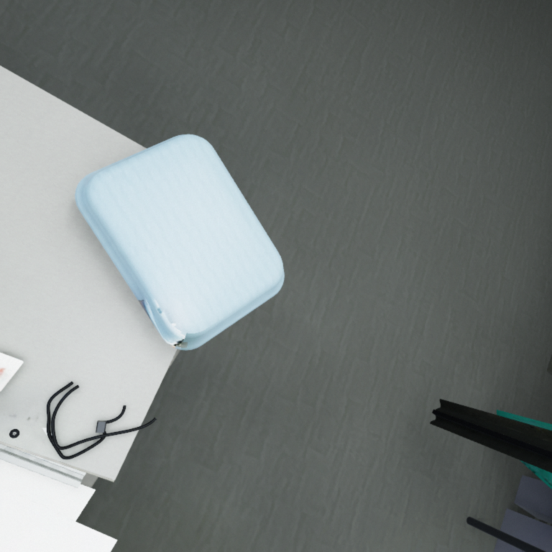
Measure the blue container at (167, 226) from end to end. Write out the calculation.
Actual span ~ 35.4 cm
Endpoints: (130, 155), (238, 320)
Apparent span = sqrt((238 - 130)**2 + (320 - 155)**2) = 197 px
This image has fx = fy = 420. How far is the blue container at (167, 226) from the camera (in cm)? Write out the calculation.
Distance = focal length * actual span / apparent span = 420 * 35.4 / 197 = 75.5 cm
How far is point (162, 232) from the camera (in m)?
0.723
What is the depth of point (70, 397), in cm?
76.4
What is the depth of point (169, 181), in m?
0.742
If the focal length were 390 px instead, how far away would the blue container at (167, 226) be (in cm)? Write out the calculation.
Distance = focal length * actual span / apparent span = 390 * 35.4 / 197 = 70.1 cm
